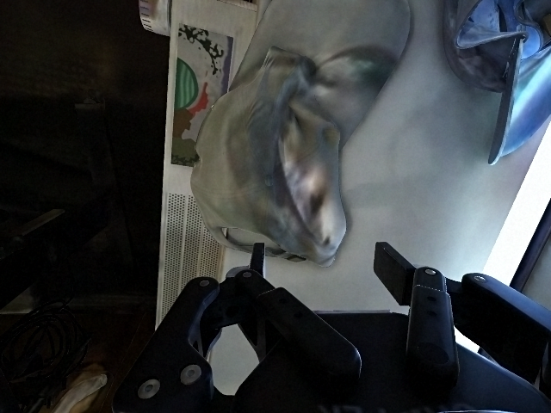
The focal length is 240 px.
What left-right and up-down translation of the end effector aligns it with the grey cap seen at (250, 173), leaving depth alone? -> left 50 millimeters, up 47 millimeters
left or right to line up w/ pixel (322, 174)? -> right
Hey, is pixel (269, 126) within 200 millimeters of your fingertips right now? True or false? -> true
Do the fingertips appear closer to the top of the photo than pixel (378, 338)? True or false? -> true
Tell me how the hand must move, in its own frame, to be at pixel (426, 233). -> right 173 millimeters, down 46 millimeters, forward 148 millimeters
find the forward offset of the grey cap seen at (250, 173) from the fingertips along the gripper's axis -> ~50 millimeters
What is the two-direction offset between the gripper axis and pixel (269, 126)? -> left 33 millimeters, up 86 millimeters
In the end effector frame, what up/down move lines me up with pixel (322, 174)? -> up 39 millimeters
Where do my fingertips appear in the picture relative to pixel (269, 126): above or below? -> below
